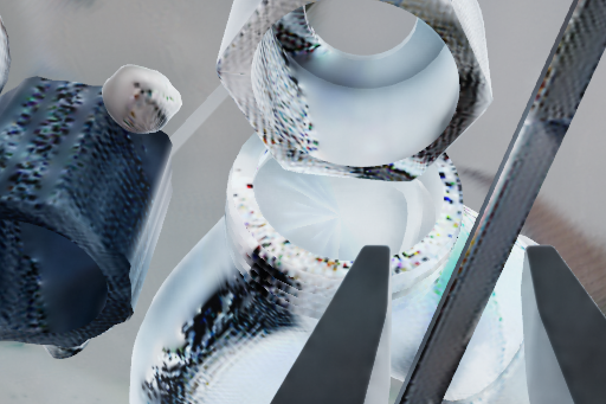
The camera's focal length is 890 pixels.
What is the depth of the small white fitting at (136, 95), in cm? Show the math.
Real size ≈ 1.4 cm
Edges: (114, 73), (165, 124)
Size in the image = √((165 − 114)² + (124 − 73)²) = 72 px
Depth = focal length × real size / size in the image = 890 × 1.4 / 72 = 17.3 cm
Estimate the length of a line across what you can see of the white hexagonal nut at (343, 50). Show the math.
Real size ≈ 4.7 cm
Edges: (224, 33), (488, 71)
Size in the image = √((488 − 224)² + (71 − 33)²) = 267 px
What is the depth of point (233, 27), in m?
0.160
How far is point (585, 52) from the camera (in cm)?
16.5
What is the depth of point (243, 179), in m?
0.176
